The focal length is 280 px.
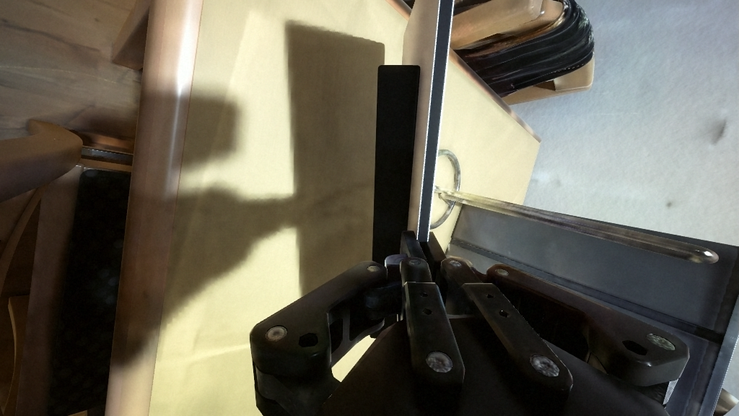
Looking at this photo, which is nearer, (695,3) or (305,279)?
(305,279)

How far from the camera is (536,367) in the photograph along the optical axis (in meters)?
0.067

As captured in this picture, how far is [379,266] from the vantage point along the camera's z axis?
11.7 centimetres

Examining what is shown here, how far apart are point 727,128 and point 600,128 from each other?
21.5cm

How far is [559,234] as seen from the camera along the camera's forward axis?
43.9cm

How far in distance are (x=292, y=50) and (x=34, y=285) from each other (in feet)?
1.630

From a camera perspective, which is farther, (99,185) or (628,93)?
(628,93)

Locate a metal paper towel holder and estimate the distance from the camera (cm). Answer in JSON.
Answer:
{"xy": [688, 250], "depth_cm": 27.0}

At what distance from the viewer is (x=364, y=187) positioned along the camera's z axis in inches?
14.14

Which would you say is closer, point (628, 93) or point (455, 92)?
point (455, 92)

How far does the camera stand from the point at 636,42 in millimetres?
709

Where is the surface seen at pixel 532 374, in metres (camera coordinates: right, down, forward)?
(0.038, 0.038, 0.065)

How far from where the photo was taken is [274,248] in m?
0.289

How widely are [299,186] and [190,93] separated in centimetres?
12.0

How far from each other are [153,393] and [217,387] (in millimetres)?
56

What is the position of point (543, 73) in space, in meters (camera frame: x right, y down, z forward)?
(0.363, -0.282, 0.592)

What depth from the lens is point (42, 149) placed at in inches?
11.14

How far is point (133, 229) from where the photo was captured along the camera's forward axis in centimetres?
21.2
